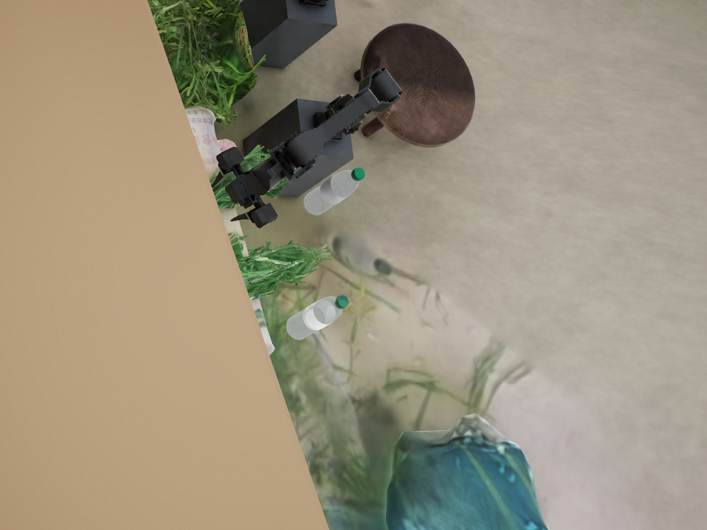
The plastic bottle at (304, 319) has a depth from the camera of 4.81 m.
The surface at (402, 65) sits 5.10 m from the camera.
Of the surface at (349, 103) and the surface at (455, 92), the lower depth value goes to the surface at (349, 103).
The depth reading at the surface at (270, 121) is 4.87 m.
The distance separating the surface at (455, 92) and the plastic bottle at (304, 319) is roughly 0.78 m.
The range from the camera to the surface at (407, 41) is 5.13 m.
